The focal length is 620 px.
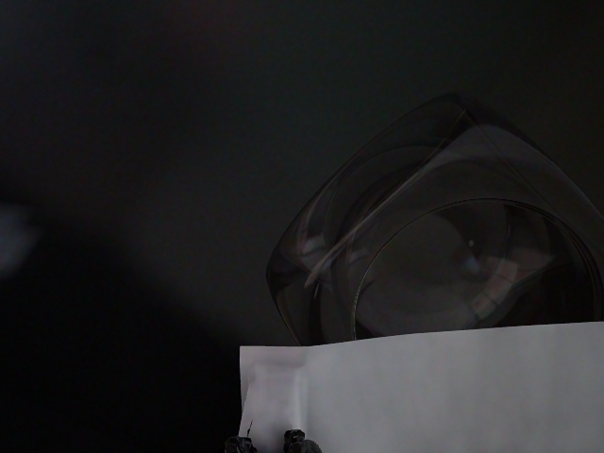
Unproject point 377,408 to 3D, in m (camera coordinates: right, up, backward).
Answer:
(0.013, -0.032, -0.109)

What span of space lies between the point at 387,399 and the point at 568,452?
38 millimetres

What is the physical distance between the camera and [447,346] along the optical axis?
11.0 centimetres

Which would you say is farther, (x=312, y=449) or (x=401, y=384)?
(x=401, y=384)

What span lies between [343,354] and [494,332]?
0.03 metres

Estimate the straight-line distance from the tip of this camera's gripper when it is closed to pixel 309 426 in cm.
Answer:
1.0

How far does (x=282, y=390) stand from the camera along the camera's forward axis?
97mm

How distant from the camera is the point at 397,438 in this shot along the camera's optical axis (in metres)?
0.11

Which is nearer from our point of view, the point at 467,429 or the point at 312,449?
the point at 312,449

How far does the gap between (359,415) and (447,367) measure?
0.02m

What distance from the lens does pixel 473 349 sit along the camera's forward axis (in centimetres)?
11.0

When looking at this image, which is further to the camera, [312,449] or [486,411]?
[486,411]

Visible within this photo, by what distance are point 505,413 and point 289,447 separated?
0.152 feet

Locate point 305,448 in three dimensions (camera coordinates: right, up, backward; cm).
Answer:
(0.0, -3.1, -8.6)

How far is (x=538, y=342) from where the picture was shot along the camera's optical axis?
11.1cm

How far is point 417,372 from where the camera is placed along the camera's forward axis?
110 millimetres

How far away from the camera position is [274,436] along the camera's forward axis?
0.09m

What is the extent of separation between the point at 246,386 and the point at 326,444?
0.02 m

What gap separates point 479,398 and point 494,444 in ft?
0.03

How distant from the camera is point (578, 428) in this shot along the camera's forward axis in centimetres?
11.5

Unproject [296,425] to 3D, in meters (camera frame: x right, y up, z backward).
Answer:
(-0.001, -0.031, -0.096)

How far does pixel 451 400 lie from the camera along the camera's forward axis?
11.2 centimetres

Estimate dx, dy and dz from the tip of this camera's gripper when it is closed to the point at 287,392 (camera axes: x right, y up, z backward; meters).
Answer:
(0.003, 0.012, -0.001)
